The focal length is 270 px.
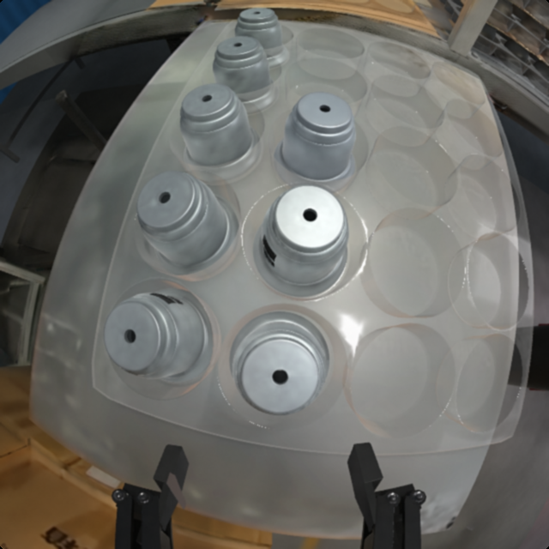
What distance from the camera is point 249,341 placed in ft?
0.578

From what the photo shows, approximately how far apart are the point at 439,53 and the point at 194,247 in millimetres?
588

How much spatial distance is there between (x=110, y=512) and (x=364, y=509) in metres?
0.581

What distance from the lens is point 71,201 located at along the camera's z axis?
3.282 ft

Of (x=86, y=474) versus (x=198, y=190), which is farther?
(x=86, y=474)

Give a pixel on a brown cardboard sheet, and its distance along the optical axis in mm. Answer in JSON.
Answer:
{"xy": [337, 4], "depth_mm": 320}

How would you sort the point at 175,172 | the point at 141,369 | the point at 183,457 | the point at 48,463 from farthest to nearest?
the point at 48,463 → the point at 175,172 → the point at 141,369 → the point at 183,457

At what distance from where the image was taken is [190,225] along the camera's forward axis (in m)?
0.185

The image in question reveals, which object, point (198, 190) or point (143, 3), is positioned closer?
point (198, 190)

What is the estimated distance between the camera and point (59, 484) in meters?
0.301

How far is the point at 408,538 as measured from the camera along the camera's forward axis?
0.047m

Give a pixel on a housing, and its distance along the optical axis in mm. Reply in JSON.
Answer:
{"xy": [304, 252], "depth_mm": 177}

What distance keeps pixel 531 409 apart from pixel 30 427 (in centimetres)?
215.8

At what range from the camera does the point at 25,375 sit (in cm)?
66.5

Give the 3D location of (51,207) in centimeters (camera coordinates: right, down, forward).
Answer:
(-114.0, -34.5, 99.8)

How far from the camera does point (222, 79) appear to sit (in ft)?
0.812

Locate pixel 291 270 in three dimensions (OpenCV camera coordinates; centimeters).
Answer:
(1.2, -0.3, 19.8)

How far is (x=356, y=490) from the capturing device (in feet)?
0.254

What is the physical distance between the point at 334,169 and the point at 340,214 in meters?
0.088

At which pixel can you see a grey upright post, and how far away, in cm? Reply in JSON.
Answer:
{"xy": [458, 40], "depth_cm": 27.9}
